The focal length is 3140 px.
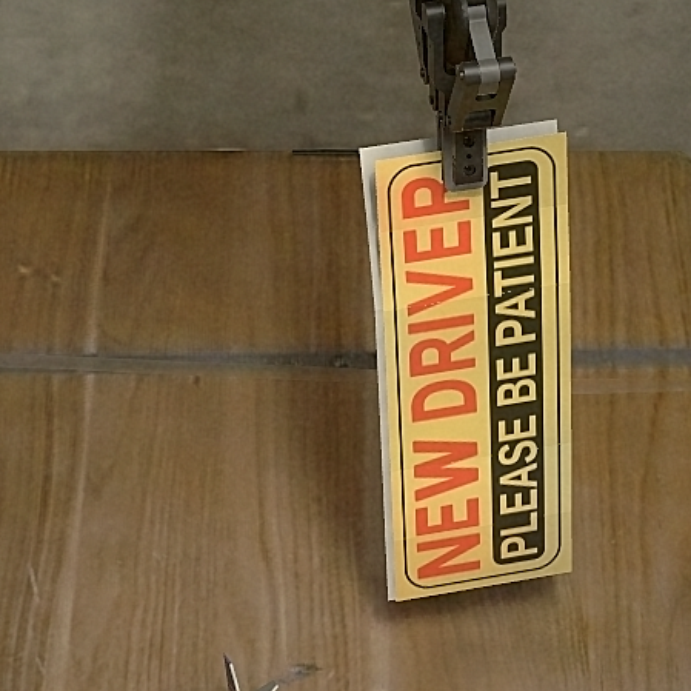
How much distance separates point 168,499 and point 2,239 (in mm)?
277

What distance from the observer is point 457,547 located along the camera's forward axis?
5.534 feet

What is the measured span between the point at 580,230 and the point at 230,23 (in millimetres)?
262

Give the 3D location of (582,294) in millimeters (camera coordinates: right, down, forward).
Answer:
(148, -32, 1963)

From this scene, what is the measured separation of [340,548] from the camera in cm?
177.8

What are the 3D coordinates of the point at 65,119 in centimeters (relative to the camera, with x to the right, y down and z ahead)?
(-18.5, -14.9, 207.1)

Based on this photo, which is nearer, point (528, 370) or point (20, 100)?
point (528, 370)

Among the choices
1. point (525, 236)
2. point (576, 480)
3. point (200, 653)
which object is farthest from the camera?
point (576, 480)

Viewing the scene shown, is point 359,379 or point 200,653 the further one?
point 359,379

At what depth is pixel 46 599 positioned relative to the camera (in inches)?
68.69

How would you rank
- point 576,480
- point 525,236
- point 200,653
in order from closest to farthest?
point 525,236 < point 200,653 < point 576,480

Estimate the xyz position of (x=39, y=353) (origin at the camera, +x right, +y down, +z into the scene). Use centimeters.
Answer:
(-18.7, 0.5, 191.6)

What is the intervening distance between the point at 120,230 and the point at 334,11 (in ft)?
0.646

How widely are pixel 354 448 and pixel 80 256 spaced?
0.839 feet

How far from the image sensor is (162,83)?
2.054 m

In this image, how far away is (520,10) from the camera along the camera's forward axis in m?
2.021

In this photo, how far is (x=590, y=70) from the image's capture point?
2049mm

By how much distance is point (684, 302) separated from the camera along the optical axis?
195.7cm

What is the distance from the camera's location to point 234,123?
2073mm

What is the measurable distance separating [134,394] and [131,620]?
0.644ft

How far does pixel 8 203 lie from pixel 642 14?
0.428 meters

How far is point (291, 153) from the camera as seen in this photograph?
208.4 cm
